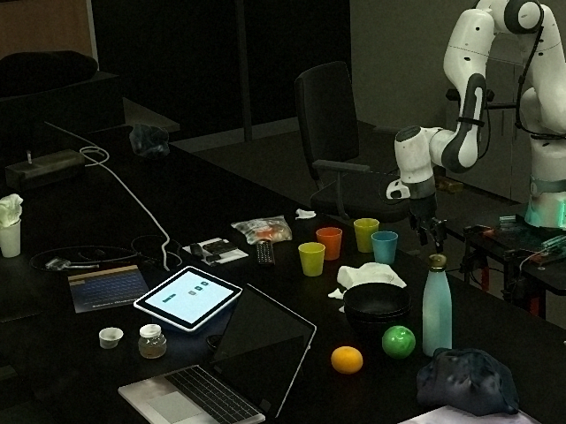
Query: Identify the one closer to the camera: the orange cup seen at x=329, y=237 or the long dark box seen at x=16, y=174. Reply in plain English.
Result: That's the orange cup.
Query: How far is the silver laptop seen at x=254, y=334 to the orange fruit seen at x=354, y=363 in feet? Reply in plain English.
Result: Close to 0.8 feet.
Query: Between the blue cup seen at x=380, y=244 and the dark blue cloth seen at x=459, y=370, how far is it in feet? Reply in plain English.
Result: approx 2.7 feet
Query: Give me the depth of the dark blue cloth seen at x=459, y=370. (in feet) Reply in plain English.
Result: Around 7.1 feet.
